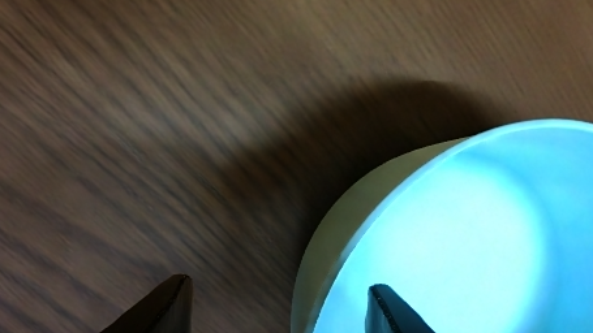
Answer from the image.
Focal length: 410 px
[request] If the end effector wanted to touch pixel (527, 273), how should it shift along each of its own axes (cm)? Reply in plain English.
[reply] Move 8.8 cm right, 3.1 cm down and 4.4 cm forward.
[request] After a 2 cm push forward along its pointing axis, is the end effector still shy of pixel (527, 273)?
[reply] yes
